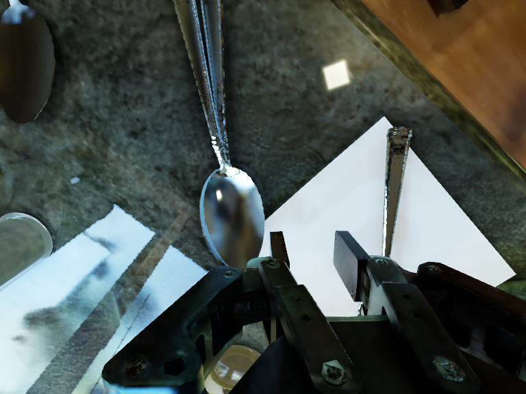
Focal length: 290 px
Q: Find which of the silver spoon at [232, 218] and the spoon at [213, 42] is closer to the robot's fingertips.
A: silver spoon
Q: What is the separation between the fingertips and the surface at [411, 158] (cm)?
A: 9.9
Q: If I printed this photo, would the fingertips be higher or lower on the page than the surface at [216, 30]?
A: lower
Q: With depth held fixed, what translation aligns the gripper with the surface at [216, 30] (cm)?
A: left: 5.2, up: 12.0
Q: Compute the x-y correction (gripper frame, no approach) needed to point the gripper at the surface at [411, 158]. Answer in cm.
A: right: 7.7, up: 4.4
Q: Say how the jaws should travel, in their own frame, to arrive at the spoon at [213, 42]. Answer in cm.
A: left: 5.4, up: 11.4, forward: 4.1
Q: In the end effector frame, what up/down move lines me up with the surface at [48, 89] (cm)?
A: up: 8.6
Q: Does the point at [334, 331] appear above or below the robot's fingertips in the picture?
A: below
